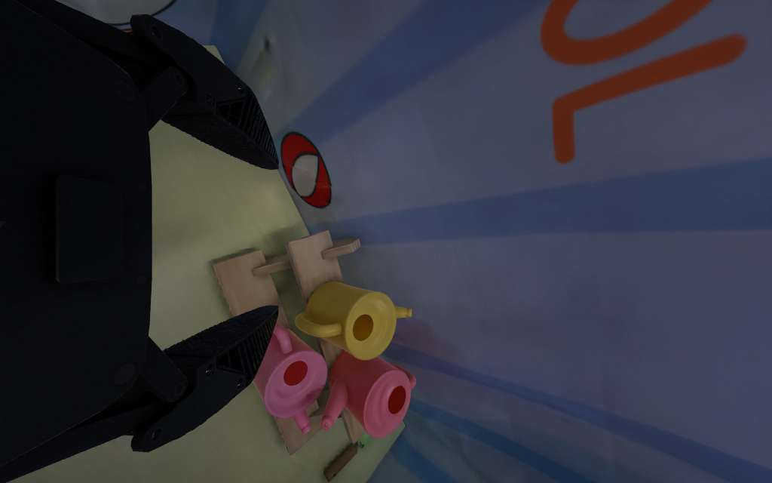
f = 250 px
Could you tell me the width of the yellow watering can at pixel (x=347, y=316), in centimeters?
9.0 centimetres
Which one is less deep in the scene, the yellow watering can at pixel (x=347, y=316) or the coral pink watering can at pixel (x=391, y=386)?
the yellow watering can
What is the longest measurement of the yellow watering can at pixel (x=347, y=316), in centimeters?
14.7 centimetres
